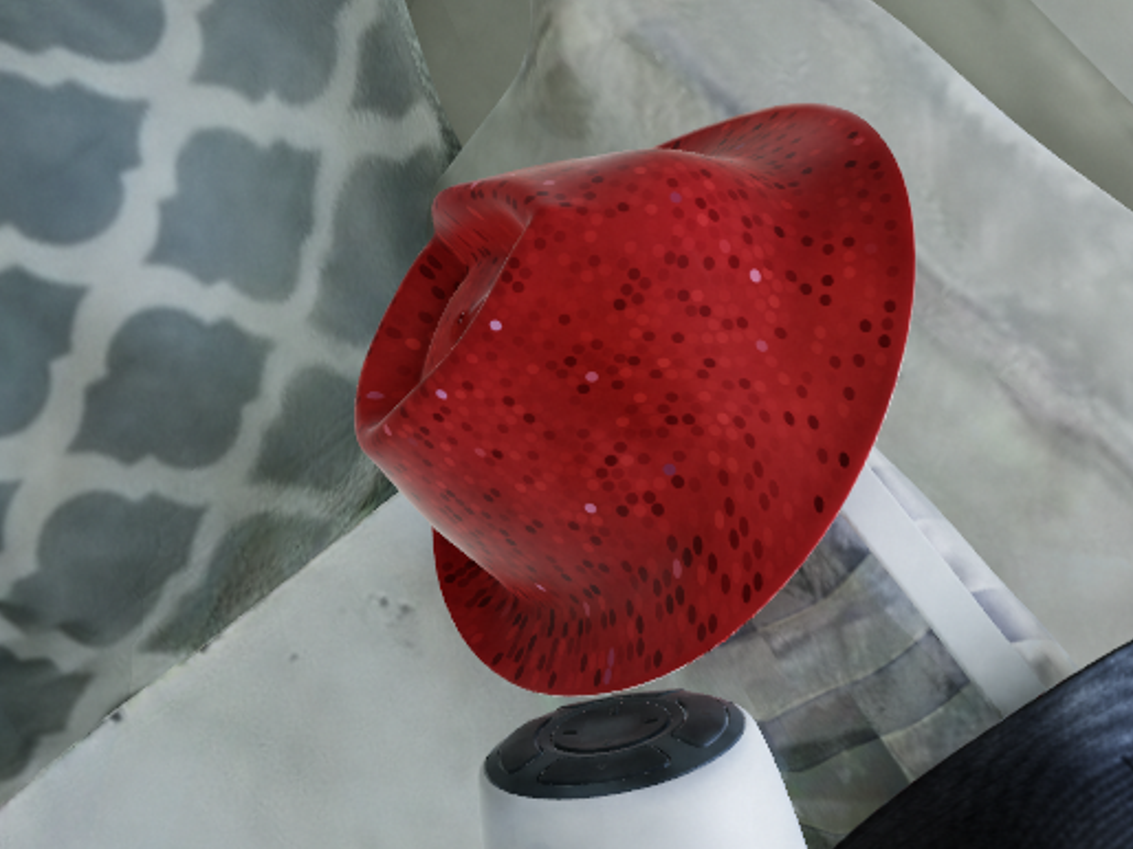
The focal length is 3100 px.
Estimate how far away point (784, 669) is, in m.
1.008
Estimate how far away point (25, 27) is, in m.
1.278
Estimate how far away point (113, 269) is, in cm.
128.9
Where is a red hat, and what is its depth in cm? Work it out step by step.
Location: (586, 520)
Endpoints: (593, 156), (714, 646)
Size in the image = sqrt((714 - 593)**2 + (646 - 156)**2) = 505 px
True size ~ 15.8 cm
Depth = focal length * true size / size in the image = 3100 * 15.8 / 505 = 97.0 cm
